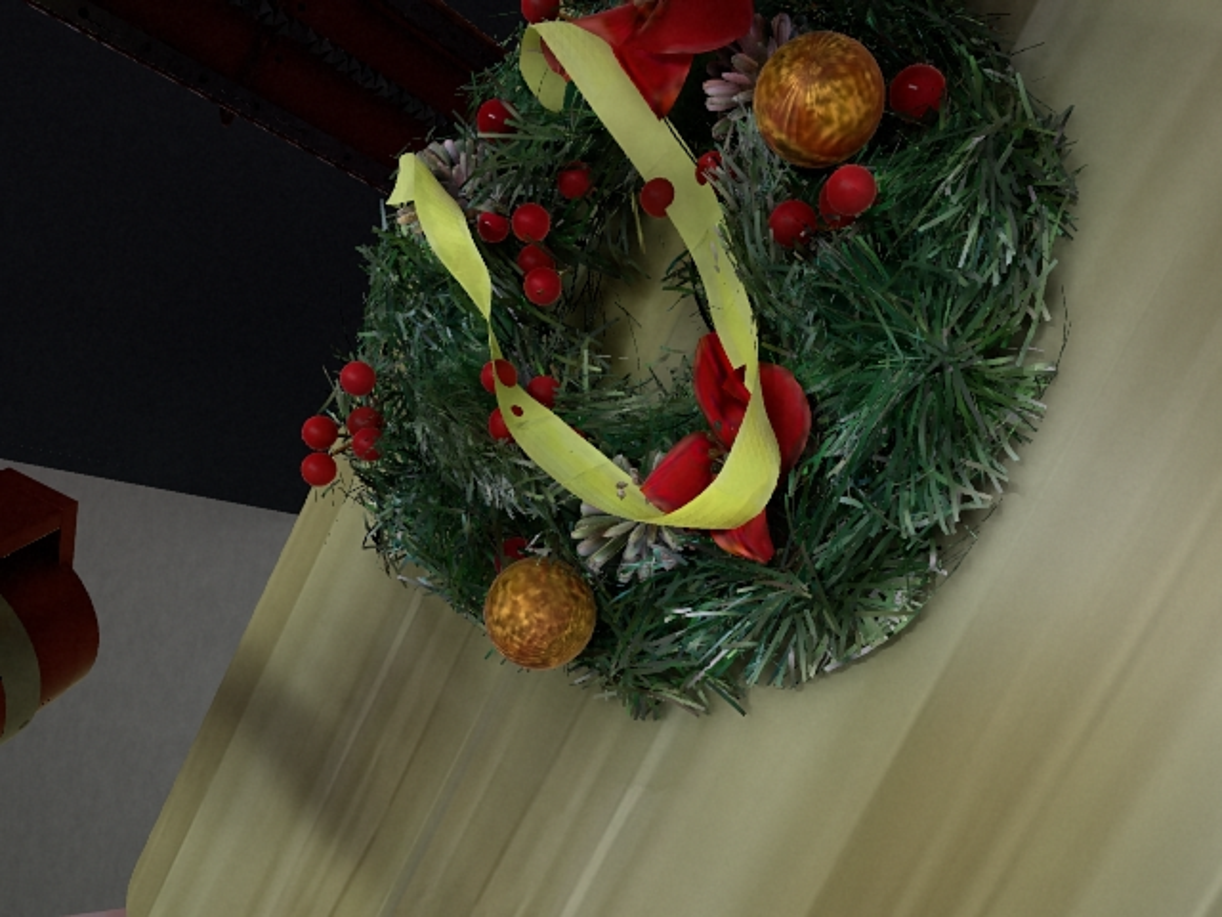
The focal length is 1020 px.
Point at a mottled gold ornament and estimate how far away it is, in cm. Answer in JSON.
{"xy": [802, 119], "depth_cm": 30.4}
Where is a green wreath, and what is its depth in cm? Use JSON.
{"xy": [825, 394], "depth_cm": 32.7}
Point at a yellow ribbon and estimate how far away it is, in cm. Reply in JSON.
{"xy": [604, 94], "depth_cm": 37.2}
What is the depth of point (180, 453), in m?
1.47
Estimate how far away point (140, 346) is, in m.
1.36
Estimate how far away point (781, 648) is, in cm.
36.3
